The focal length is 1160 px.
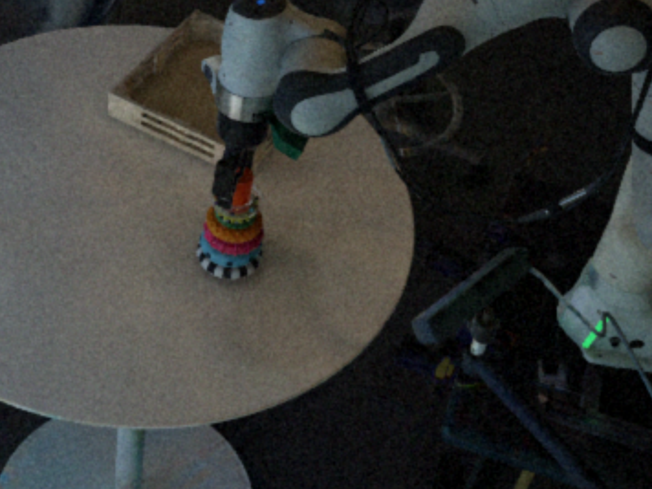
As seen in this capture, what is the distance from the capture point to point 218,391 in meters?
1.723

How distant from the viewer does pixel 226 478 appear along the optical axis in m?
2.818

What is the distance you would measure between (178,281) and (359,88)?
53.5 cm

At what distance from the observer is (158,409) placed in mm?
1686

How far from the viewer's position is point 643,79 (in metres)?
1.529

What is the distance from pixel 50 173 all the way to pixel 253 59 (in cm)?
57.6

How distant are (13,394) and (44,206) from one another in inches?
14.62

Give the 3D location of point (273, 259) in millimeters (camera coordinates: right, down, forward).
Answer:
(-86, 24, 1912)

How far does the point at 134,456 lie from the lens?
8.280ft

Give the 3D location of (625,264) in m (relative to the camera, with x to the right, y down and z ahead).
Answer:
(0.456, 0.031, 1.760)

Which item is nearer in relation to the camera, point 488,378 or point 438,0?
point 488,378

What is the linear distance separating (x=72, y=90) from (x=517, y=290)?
87.2 cm

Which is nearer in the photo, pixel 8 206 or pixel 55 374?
pixel 55 374

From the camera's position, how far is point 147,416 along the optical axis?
167.5 cm

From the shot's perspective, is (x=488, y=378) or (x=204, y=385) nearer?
(x=488, y=378)

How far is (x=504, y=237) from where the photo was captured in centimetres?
203.1

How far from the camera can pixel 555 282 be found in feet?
6.645
